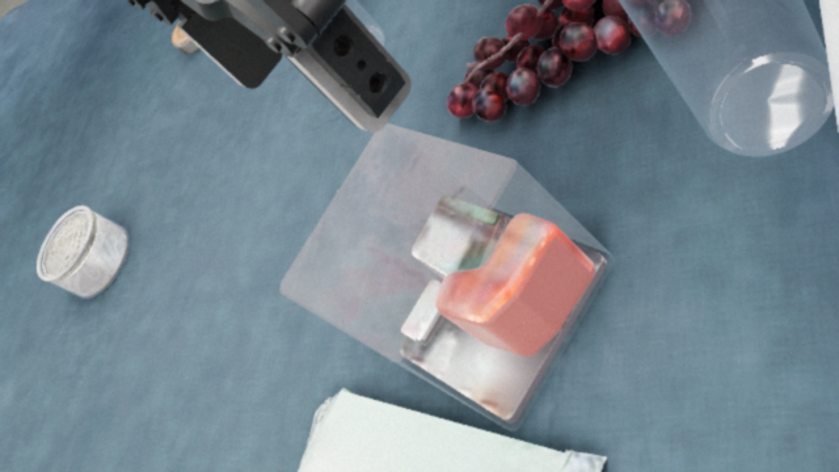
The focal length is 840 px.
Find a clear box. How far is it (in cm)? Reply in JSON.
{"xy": [424, 260], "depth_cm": 31.7}
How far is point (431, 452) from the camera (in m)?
0.37
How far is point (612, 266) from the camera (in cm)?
37.7
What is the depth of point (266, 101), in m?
0.61
